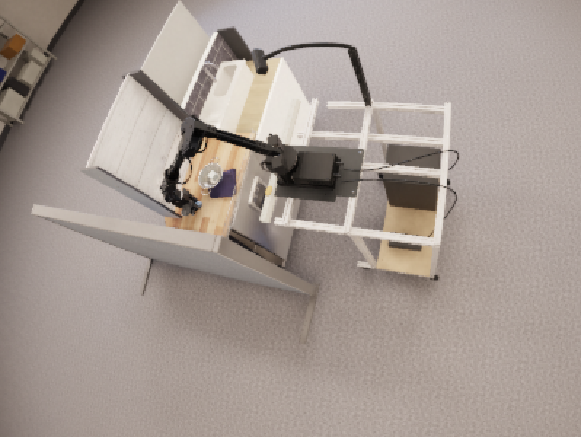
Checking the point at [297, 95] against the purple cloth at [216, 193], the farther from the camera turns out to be the point at [297, 95].
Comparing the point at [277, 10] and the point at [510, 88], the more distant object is the point at [277, 10].
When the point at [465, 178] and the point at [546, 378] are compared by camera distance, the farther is the point at [465, 178].
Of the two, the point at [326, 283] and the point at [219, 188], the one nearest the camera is the point at [219, 188].
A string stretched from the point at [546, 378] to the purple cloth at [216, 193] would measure 1.50 meters.
